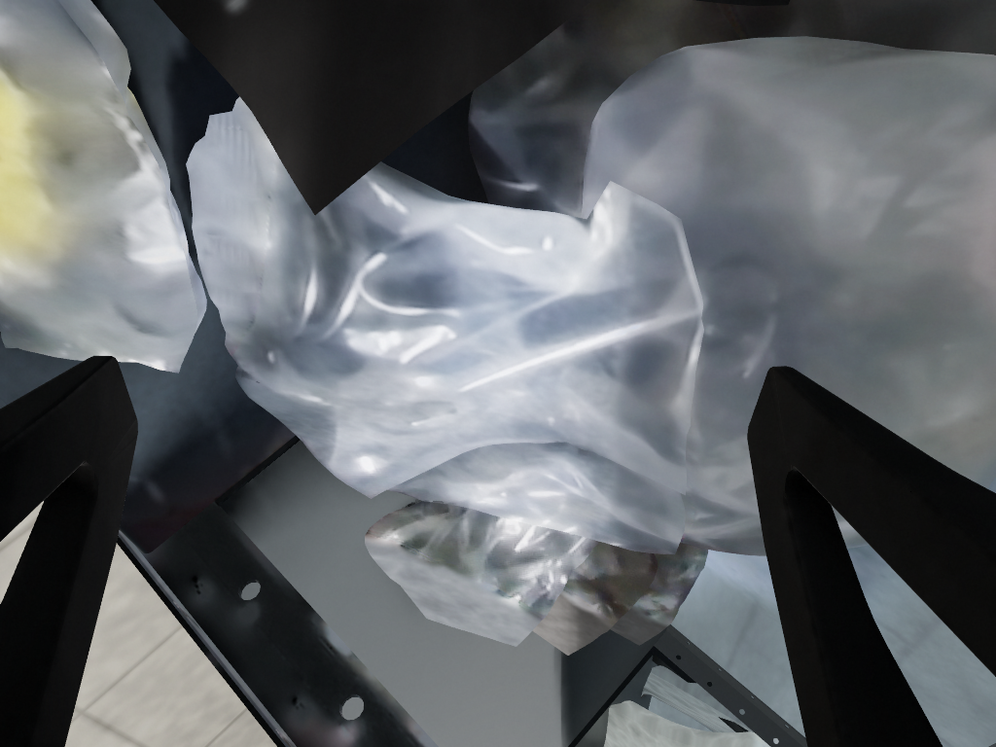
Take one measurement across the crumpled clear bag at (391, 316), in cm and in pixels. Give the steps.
Physical size ≈ 15.9 cm
Edges: (201, 273), (694, 386)
Size in pixels = √((694 - 201)² + (386 - 273)²) = 506 px
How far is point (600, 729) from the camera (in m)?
1.31
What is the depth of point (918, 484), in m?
0.08
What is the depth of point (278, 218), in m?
0.22
